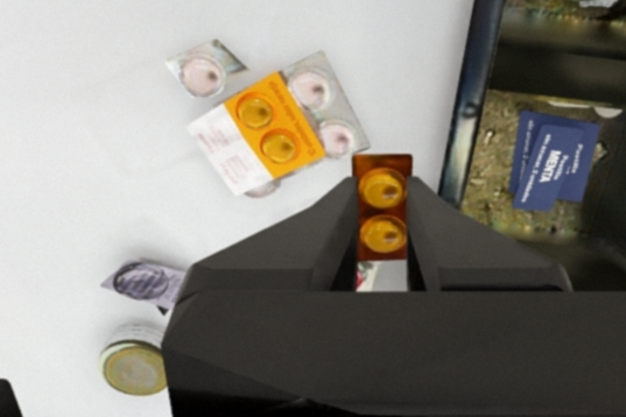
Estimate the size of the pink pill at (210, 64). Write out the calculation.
True size ≈ 1.9 cm
Edge pixels: (180, 84), (230, 51)
Apparent size = √((230 − 180)² + (84 − 51)²) = 60 px
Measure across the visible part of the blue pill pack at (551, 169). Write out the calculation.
True size ≈ 1.3 cm
Edge pixels: (528, 160), (565, 175)
Apparent size = √((565 − 528)² + (175 − 160)²) = 40 px
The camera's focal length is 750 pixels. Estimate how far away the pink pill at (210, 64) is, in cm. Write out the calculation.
Distance = focal length × true size ÷ apparent size = 750 × 1.9 ÷ 60 = 23.8 cm
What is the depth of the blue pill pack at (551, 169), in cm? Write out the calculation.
Distance = focal length × true size ÷ apparent size = 750 × 1.3 ÷ 40 = 24.4 cm
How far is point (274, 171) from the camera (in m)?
0.239
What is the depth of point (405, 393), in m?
0.094
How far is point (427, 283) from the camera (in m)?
0.126
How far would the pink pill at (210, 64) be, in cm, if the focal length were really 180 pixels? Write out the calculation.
Distance = focal length × true size ÷ apparent size = 180 × 1.9 ÷ 60 = 5.7 cm
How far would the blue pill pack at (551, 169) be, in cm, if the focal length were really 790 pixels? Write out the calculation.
Distance = focal length × true size ÷ apparent size = 790 × 1.3 ÷ 40 = 25.7 cm
